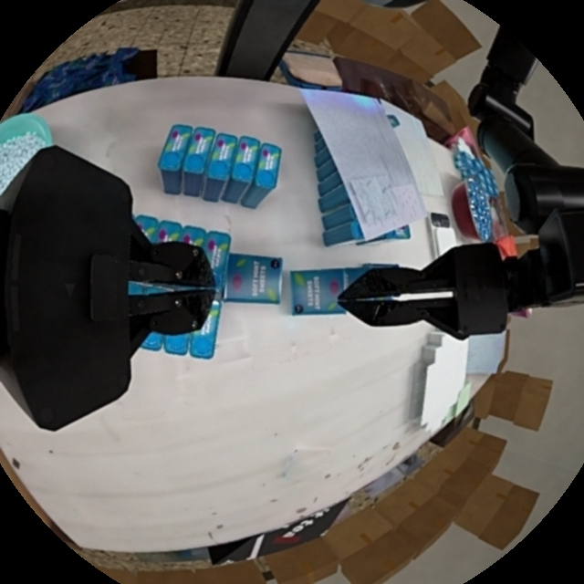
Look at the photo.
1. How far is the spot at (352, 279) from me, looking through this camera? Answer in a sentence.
The photo places the spot at (352, 279) at a depth of 43.9cm.
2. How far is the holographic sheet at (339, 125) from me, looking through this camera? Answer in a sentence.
The photo places the holographic sheet at (339, 125) at a depth of 38.1cm.
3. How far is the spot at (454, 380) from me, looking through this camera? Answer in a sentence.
The photo places the spot at (454, 380) at a depth of 63.8cm.
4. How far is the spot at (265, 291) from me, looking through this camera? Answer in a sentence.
The photo places the spot at (265, 291) at a depth of 39.7cm.
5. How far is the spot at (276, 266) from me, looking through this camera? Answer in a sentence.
The photo places the spot at (276, 266) at a depth of 40.4cm.
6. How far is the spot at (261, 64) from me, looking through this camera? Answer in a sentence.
The photo places the spot at (261, 64) at a depth of 38.1cm.
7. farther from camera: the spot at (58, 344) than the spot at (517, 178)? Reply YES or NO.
NO
